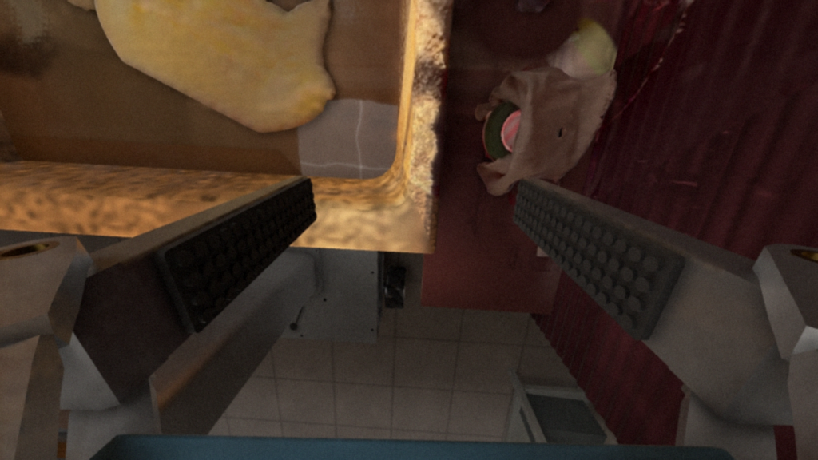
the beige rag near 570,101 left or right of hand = right
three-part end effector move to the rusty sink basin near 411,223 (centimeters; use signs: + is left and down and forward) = (0, 6, 10)
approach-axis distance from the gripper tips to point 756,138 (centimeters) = 9
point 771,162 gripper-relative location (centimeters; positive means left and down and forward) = (-27, -1, 7)
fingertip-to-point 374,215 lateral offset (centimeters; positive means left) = 4
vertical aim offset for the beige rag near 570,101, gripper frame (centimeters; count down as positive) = -6
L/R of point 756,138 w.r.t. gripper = right
